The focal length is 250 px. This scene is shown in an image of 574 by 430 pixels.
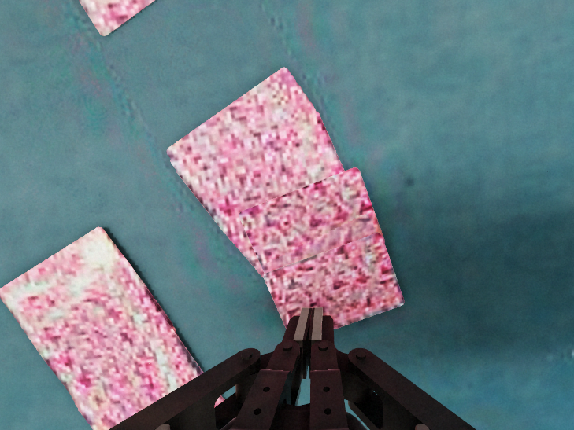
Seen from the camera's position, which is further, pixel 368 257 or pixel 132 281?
pixel 132 281

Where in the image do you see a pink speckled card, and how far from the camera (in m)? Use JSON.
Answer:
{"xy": [348, 293], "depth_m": 0.171}

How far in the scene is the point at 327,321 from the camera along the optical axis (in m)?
0.154

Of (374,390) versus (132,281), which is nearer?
(374,390)

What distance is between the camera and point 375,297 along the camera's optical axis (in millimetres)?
168

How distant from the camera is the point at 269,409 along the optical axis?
8.8 cm

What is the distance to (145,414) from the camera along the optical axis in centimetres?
10.0

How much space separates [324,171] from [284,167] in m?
0.026

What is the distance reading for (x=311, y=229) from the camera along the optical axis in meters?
0.169

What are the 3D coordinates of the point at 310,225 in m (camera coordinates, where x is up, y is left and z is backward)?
(-0.007, -0.018, -0.169)

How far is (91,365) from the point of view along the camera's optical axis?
0.695 feet

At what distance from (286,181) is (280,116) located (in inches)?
1.65

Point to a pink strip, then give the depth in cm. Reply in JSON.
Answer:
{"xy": [230, 147], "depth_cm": 17.2}

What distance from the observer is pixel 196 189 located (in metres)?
0.180

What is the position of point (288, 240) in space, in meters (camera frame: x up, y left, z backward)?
(-0.017, -0.003, -0.173)

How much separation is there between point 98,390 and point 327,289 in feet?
0.603

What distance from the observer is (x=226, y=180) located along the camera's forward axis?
176 millimetres

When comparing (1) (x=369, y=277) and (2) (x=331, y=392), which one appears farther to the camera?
(1) (x=369, y=277)

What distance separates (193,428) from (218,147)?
14.3 cm
